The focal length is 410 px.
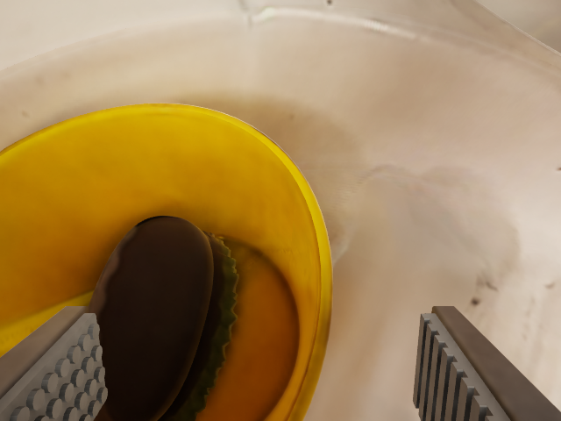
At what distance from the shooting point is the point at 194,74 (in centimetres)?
19.7

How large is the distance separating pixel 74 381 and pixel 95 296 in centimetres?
16.2

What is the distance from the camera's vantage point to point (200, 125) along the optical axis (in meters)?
0.176

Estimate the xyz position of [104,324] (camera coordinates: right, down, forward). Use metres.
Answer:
(-0.093, 0.061, 0.218)

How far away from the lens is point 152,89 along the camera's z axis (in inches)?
7.62

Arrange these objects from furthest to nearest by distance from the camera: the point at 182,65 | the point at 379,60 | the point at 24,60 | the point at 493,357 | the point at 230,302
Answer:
the point at 230,302
the point at 379,60
the point at 182,65
the point at 24,60
the point at 493,357

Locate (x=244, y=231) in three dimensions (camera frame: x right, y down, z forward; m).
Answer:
(-0.022, 0.013, 0.249)

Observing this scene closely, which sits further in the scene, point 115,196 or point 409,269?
point 409,269

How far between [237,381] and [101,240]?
11.1 centimetres

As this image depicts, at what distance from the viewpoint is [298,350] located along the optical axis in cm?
22.8

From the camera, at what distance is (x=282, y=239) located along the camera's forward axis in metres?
0.211

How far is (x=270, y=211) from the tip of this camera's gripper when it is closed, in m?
0.111

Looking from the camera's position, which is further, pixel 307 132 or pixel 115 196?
pixel 307 132

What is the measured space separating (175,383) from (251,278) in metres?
0.074

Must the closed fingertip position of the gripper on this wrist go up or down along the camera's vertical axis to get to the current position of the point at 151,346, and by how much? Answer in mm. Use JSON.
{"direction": "down", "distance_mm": 38}

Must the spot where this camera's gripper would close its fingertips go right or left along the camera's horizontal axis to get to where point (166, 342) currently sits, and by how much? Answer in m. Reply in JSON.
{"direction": "left", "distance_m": 0.053}

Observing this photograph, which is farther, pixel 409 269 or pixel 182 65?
pixel 409 269

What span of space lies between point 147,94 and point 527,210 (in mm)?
232

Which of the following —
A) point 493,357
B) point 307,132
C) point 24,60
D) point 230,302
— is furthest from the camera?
point 307,132

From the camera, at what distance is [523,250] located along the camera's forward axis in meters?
0.246

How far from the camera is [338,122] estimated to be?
0.252 metres

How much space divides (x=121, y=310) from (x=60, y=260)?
0.138 feet

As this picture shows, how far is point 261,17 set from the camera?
0.598ft

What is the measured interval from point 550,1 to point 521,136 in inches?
15.47

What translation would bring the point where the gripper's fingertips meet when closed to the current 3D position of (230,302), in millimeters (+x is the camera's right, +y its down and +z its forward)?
(-25, 23, 144)

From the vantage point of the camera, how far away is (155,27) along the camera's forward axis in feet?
0.560

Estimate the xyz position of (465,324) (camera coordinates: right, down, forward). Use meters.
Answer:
(0.036, 0.022, 0.079)
